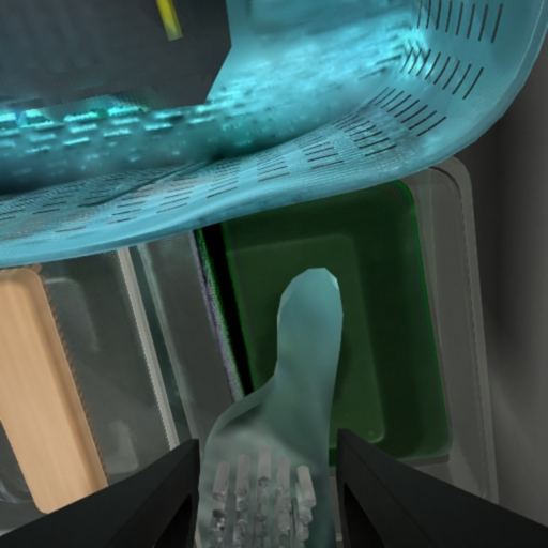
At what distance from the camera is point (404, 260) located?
0.23m

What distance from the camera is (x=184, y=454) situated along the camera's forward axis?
12.0cm

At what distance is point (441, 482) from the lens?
3.54 inches

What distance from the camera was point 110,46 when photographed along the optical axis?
19.7 centimetres

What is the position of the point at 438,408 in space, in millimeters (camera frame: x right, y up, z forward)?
(82, -67, 265)

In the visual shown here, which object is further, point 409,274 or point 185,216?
point 409,274

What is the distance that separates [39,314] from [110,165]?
0.233 ft

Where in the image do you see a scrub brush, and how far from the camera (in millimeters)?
[260, 489], 126 millimeters

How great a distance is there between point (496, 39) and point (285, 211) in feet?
0.34

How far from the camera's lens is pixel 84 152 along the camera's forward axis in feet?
0.73

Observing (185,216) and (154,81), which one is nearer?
(185,216)

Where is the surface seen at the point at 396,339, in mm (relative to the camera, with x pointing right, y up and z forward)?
(57, -31, 248)

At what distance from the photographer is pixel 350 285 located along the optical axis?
23.7 centimetres

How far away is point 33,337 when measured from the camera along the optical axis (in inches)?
9.11

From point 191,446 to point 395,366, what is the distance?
0.490ft

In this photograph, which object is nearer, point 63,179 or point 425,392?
point 63,179

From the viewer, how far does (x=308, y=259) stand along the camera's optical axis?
23.1 centimetres

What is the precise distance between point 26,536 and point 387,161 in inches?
4.78

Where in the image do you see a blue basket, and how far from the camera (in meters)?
(297, 63), 0.207 meters
